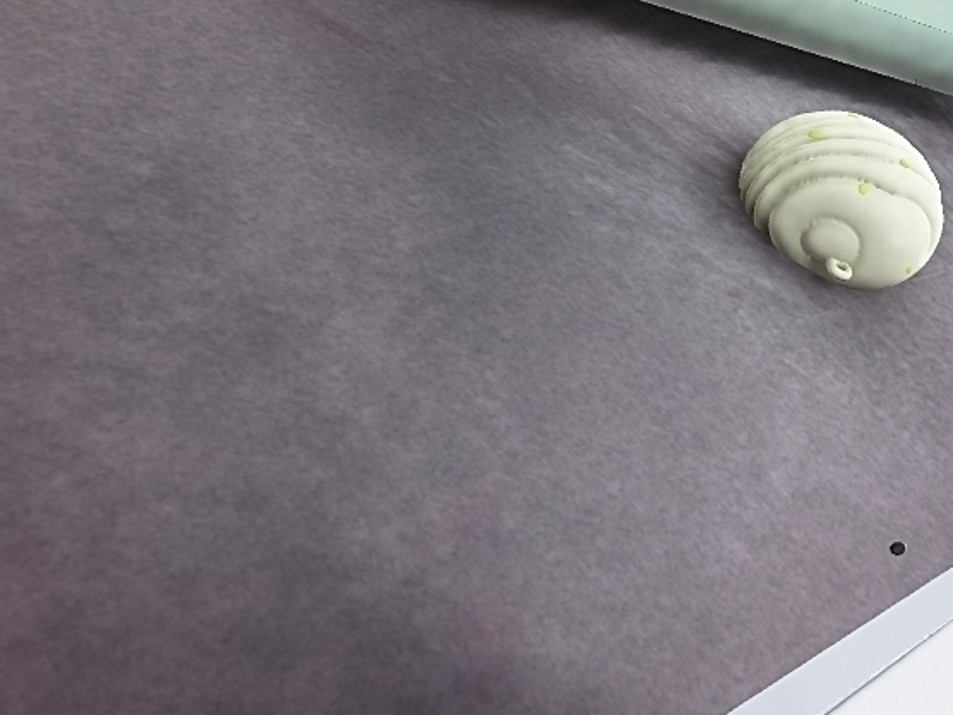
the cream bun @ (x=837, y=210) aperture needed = 2.3 inches
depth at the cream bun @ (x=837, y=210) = 11.4 inches
